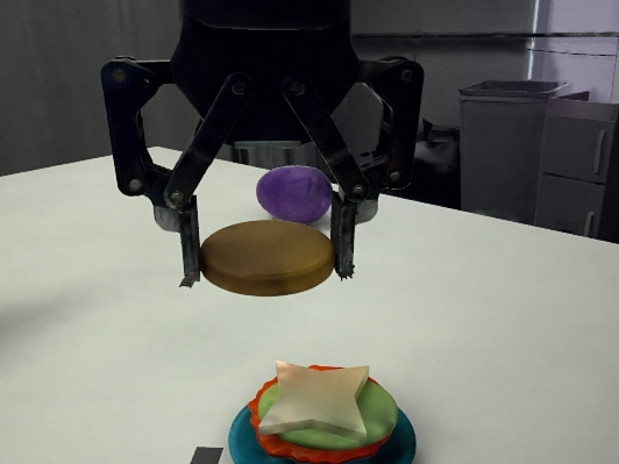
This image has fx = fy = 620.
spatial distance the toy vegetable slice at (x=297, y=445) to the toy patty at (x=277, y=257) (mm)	95
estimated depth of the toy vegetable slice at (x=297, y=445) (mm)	306
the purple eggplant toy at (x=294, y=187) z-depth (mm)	651
